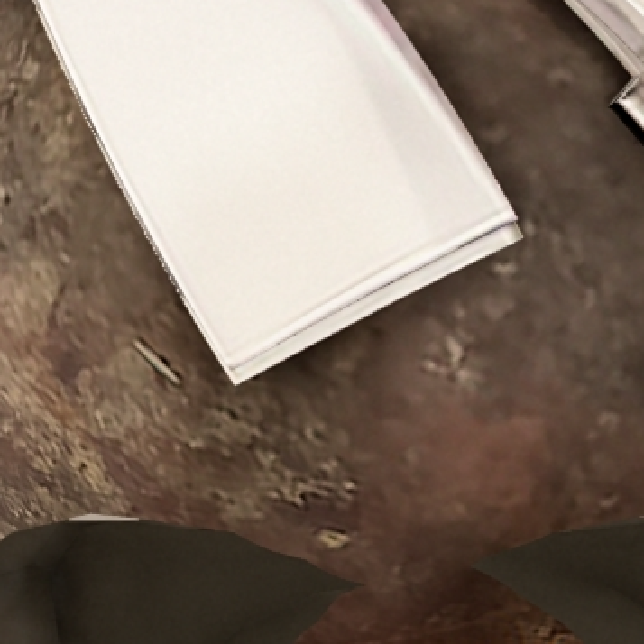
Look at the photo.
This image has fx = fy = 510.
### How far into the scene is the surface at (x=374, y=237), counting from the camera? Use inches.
It's roughly 3.0 inches from the lens.

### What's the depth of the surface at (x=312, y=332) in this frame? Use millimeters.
I'd estimate 83 millimeters.

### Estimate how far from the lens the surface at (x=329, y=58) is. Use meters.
0.070 meters or so.

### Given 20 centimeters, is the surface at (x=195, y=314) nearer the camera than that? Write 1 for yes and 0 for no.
1

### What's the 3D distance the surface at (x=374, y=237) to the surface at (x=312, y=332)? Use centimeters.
Straight line: 1.9 centimeters.

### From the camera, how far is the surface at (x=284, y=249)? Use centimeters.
7.8 centimeters.

